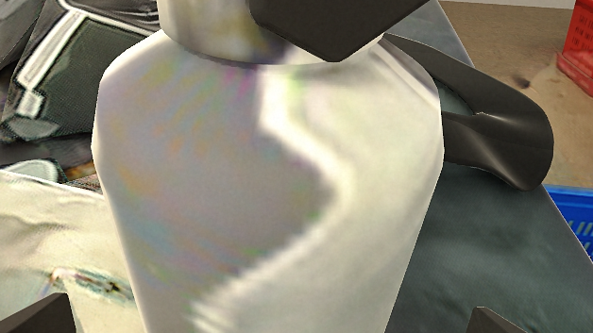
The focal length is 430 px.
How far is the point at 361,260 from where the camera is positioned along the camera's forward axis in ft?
0.21

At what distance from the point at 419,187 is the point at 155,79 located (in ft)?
0.14

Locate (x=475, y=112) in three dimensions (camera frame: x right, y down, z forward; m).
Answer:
(0.143, -0.043, 0.345)

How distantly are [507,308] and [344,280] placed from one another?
17.4 centimetres

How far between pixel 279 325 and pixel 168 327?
0.078 ft

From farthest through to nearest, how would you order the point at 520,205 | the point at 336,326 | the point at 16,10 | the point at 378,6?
the point at 16,10, the point at 520,205, the point at 336,326, the point at 378,6

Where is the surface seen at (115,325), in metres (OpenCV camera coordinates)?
(-0.069, 0.061, 0.160)

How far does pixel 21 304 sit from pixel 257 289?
151mm

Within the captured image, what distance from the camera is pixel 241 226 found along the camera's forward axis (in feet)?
0.19

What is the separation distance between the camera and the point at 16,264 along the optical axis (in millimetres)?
182

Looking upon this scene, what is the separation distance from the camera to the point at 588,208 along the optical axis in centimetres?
92.1

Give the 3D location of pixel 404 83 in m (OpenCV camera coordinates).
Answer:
(0.017, -0.013, 0.069)

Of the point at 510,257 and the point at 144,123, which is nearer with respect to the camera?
the point at 144,123

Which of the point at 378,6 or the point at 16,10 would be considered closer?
the point at 378,6

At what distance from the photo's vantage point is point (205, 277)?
64mm

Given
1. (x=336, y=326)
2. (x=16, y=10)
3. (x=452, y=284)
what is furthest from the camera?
(x=16, y=10)

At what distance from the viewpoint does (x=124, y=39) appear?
0.862ft

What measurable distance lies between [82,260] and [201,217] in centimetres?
15.2

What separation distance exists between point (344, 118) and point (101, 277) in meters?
0.16

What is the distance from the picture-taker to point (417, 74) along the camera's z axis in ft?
0.25

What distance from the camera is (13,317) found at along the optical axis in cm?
8.5

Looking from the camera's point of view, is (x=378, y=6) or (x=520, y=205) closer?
(x=378, y=6)

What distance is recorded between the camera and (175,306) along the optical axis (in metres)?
0.07
